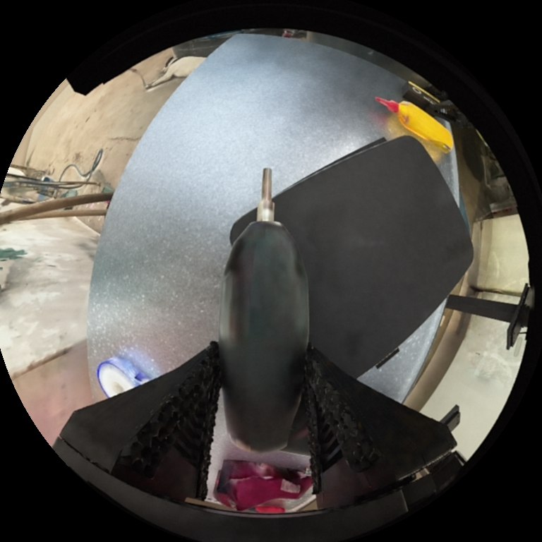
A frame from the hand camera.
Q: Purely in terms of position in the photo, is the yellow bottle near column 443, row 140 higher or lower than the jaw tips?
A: higher
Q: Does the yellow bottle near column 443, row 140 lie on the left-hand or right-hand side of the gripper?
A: right
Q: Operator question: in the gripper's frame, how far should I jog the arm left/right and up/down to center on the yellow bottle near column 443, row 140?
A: right: 28.9cm / up: 21.3cm
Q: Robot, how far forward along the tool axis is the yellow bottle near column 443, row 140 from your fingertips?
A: 16.6cm
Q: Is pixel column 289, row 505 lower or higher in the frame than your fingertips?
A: lower
